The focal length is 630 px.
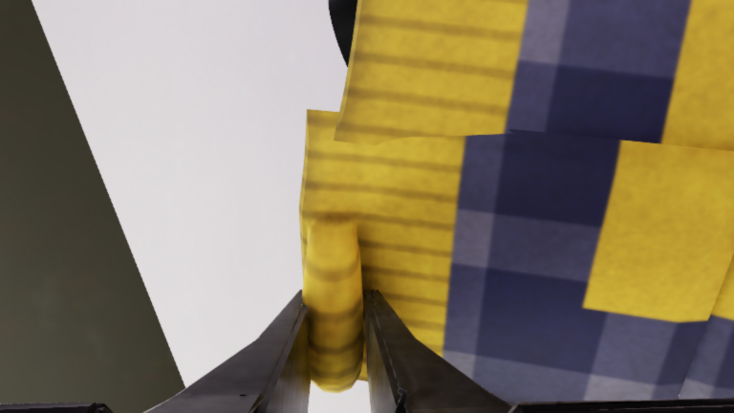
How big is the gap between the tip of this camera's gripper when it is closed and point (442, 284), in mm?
24

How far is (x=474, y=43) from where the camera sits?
120 millimetres

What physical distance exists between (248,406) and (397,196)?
6.3 centimetres

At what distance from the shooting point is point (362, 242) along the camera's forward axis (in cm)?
13.8

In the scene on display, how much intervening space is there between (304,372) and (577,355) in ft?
0.206

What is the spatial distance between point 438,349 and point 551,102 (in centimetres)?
6.5

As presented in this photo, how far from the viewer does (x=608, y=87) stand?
117mm

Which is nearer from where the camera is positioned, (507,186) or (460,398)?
(460,398)

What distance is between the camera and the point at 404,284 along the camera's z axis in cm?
14.3

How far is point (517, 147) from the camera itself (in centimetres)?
12.1

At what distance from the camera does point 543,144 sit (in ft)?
0.395

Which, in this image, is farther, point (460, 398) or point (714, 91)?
point (714, 91)

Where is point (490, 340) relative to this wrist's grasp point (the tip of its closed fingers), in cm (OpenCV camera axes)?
(3.6, 1.5, 0.6)

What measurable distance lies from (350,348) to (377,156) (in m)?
0.040

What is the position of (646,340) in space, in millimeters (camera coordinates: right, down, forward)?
(61, 29, 137)

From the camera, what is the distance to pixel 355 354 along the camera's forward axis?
132 mm

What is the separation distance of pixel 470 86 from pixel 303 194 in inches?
1.63

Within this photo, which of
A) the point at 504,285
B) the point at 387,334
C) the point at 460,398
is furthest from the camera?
the point at 504,285

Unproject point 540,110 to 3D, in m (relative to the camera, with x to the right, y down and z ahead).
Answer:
(0.033, -0.018, 0.120)

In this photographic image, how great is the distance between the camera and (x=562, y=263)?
132 millimetres

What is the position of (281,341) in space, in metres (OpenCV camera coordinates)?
(-0.014, 0.022, 0.105)

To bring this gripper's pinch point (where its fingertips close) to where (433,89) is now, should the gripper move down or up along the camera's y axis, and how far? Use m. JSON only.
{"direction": "up", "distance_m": 0.039}

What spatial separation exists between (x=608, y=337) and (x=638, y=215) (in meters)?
0.032

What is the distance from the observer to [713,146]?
0.379ft

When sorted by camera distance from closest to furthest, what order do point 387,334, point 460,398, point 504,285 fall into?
point 460,398 < point 387,334 < point 504,285

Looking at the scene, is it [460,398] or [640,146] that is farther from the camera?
[640,146]
